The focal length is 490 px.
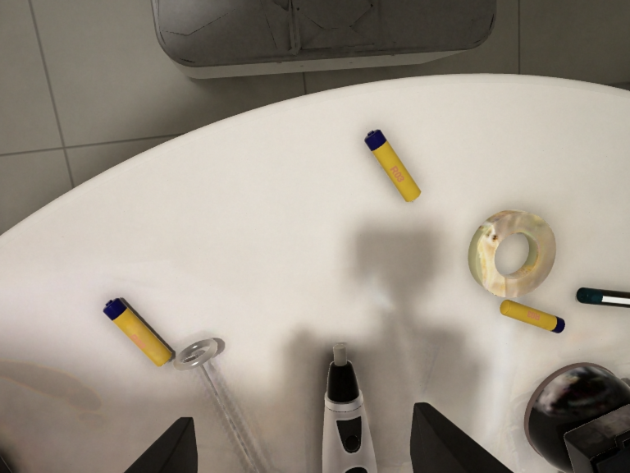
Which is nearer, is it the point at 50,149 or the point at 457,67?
the point at 50,149

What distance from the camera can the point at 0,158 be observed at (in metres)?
0.87

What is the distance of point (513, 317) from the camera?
0.926ft

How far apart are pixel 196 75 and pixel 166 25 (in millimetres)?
147

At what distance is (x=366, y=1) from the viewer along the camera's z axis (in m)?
0.69

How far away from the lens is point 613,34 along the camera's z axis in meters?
1.03

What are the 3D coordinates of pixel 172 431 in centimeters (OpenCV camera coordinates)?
(-2.8, 3.9, 9.7)

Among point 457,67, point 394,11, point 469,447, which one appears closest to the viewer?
point 469,447

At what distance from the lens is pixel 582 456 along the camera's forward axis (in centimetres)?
25.8

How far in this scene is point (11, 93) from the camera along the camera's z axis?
0.85 metres

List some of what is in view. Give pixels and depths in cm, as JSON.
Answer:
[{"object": "yellow battery", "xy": [411, 187], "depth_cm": 25.1}, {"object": "marbled ring", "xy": [490, 239], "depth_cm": 26.7}, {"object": "dark battery", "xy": [609, 300], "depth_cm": 29.1}]

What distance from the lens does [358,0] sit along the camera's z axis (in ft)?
2.26

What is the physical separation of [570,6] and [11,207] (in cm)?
116.9

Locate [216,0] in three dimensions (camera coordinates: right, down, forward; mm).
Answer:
(-133, -318, 655)

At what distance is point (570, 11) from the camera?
1.01 metres

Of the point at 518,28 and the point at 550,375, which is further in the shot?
the point at 518,28

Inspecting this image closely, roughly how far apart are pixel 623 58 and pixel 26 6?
3.867 feet

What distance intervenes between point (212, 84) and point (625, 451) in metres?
0.84
